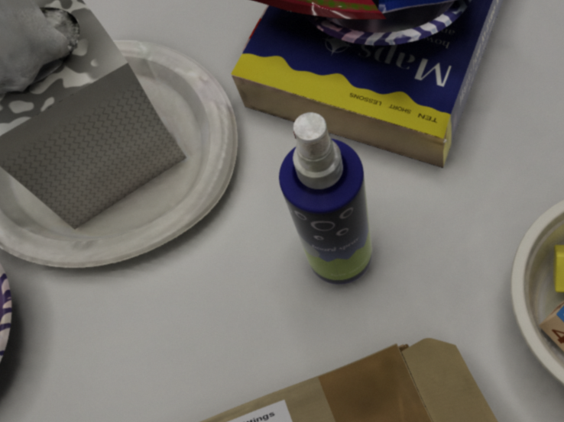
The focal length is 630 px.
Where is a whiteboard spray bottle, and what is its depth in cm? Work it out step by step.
Location: (328, 238)
Edge pixels: (293, 221), (366, 204)
Size in pixels = sqrt((366 - 293)^2 + (221 - 204)^2) = 75 px
Physical size: about 4.8 cm
Distance = focal length * physical size / size in pixels = 630 * 4.8 / 75 = 40.3 cm
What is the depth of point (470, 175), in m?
0.53
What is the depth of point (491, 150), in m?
0.54
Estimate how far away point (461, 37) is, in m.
0.53
